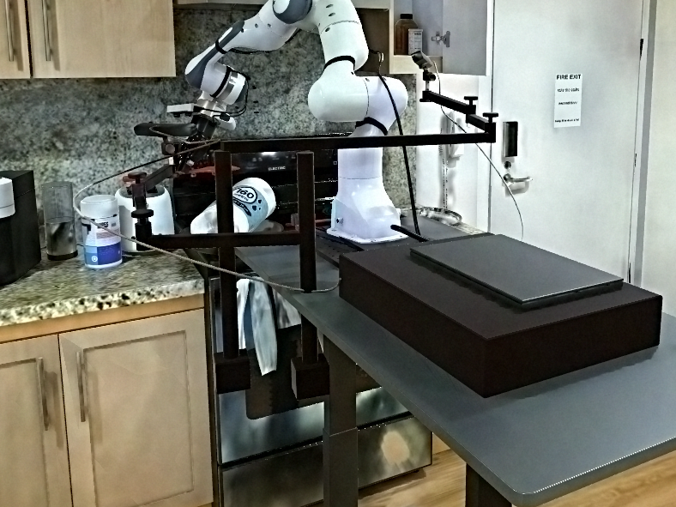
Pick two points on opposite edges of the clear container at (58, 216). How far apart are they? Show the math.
Actual size ≈ 23.5 cm
Endpoints: (56, 187), (63, 259)
Size in pixels = √((63 − 56)² + (259 − 187)²) = 72 px
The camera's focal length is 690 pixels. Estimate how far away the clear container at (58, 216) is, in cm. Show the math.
Depth = focal length × actual size ÷ size in pixels = 690 × 23.5 ÷ 72 = 225.2 cm
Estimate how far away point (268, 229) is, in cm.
223.4
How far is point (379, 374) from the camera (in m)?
1.048
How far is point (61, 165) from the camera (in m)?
2.338
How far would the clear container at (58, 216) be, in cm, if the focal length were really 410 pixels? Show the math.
Depth = focal length × actual size ÷ size in pixels = 410 × 23.5 ÷ 72 = 133.8 cm
